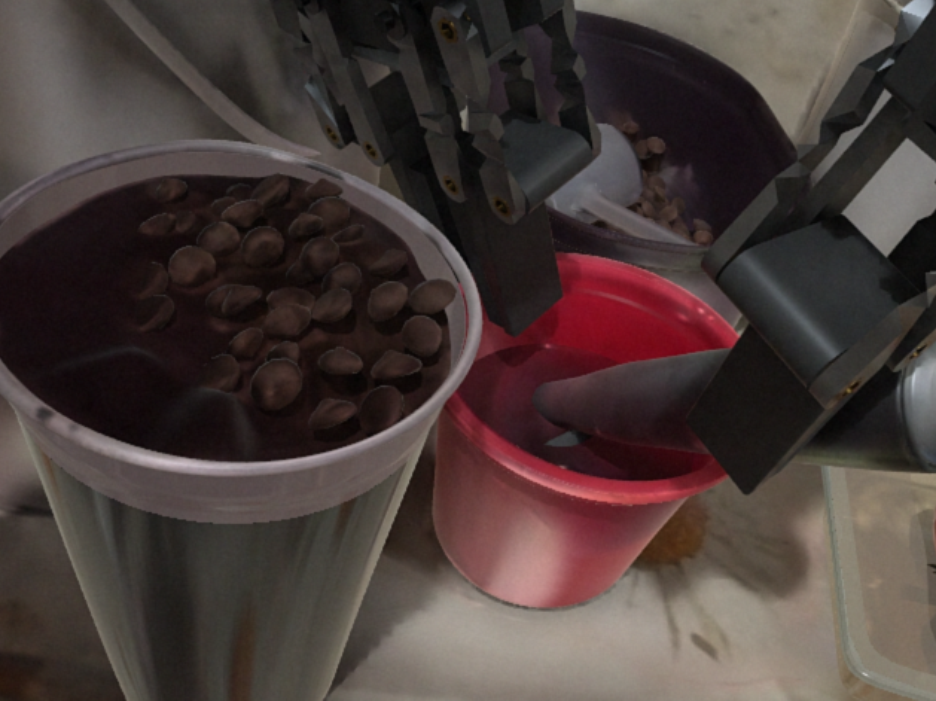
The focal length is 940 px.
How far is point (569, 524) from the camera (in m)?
0.259
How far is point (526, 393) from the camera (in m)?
0.306
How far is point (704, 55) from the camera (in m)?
0.471
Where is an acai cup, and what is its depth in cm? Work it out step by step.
Location: (259, 426)
Edges: (17, 420), (436, 420)
Size in pixels = 436 − 17 = 419 px
True size ≈ 6.9 cm
Distance = focal length × true size / size in pixels = 940 × 6.9 / 419 = 15.5 cm
